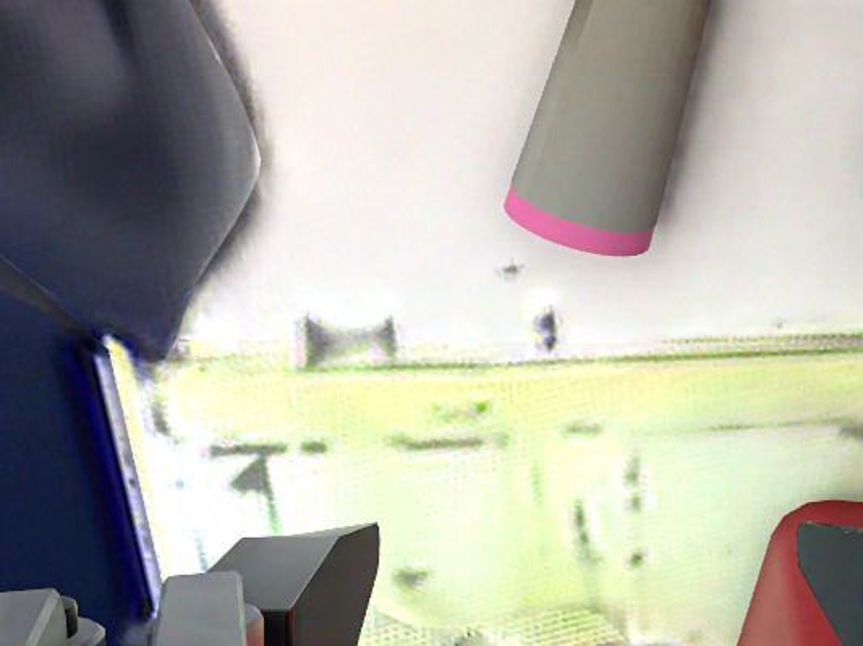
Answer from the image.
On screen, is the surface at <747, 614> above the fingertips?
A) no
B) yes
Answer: A)
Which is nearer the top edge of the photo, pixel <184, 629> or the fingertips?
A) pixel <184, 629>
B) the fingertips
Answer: B)
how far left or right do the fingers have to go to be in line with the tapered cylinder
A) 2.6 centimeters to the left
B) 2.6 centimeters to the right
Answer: B)
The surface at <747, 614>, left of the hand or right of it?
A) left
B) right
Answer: B)
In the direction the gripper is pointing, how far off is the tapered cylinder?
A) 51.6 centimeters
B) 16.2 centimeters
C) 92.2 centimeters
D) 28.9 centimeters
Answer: B)
